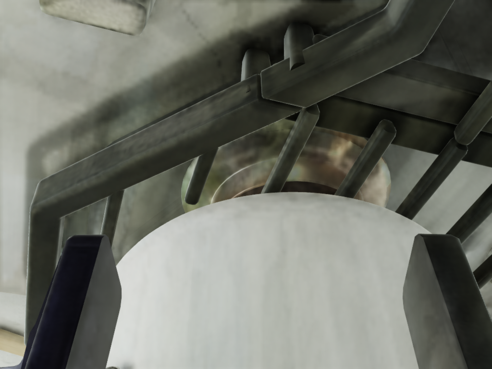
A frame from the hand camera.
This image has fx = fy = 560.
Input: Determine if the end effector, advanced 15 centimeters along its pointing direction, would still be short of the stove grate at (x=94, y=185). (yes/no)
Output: No
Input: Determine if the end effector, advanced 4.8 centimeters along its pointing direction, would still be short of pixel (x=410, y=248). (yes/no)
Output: Yes
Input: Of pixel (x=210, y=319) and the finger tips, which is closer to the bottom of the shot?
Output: Pixel (x=210, y=319)
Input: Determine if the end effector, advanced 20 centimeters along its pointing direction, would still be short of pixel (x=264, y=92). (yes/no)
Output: No
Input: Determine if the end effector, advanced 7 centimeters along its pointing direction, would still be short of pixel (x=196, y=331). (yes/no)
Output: No
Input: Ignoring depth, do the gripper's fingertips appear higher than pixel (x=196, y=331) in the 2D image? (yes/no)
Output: Yes
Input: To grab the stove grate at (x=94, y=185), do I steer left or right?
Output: Left
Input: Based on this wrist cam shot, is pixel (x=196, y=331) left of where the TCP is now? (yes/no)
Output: Yes
